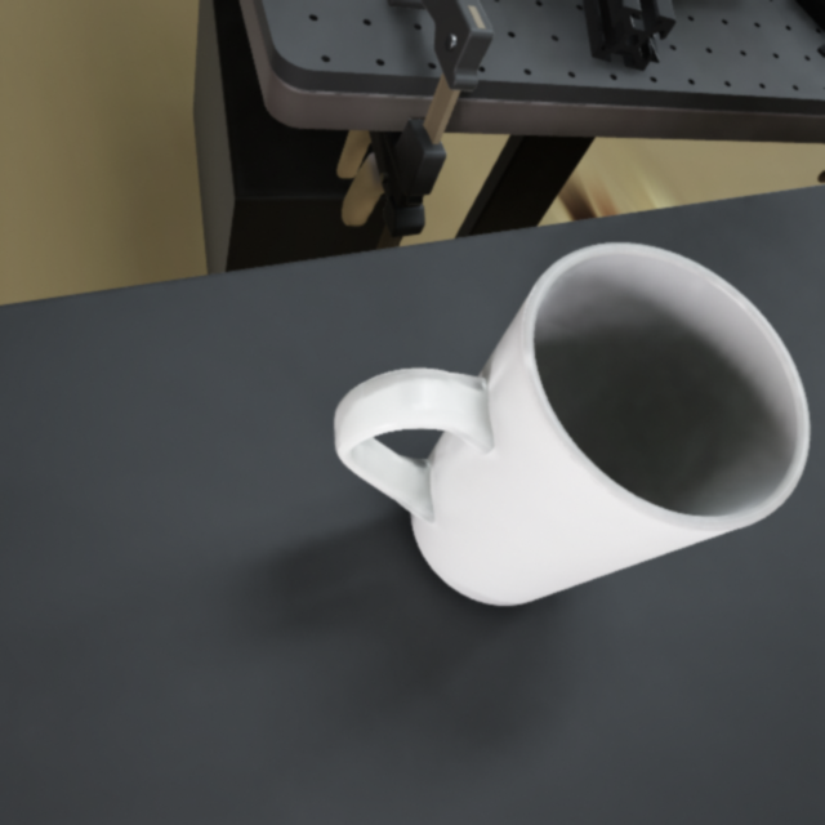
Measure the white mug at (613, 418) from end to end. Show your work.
Actual size ≈ 13.7 cm
Edge pixels: (416, 542), (768, 322)
Size in the image = √((768 − 416)² + (542 − 322)²) = 415 px
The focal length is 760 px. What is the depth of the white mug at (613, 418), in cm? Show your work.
Distance from the camera = focal length × actual size ÷ size in the image = 760 × 13.7 ÷ 415 = 25.1 cm
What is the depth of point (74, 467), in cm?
26.6
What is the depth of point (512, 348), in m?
0.20
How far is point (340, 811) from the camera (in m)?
0.24
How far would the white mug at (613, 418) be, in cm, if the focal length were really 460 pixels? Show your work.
Distance from the camera = focal length × actual size ÷ size in the image = 460 × 13.7 ÷ 415 = 15.2 cm
